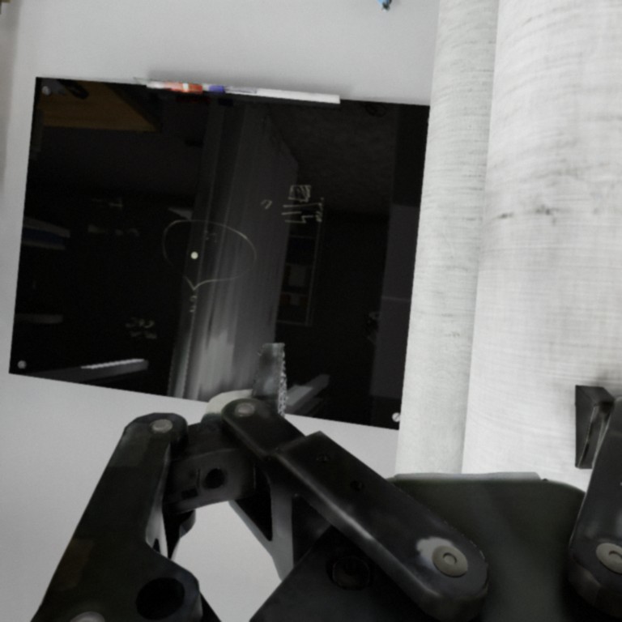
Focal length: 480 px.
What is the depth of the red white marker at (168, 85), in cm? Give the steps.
Physical span ≈ 16.5 cm
Edges: (146, 83), (202, 89)
Apparent span = √((202 − 146)² + (89 − 83)²) = 56 px
Depth = focal length × physical span / apparent span = 480 × 16.5 / 56 = 141.4 cm
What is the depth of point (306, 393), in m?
1.329
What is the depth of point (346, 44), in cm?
135.8
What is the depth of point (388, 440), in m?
1.353
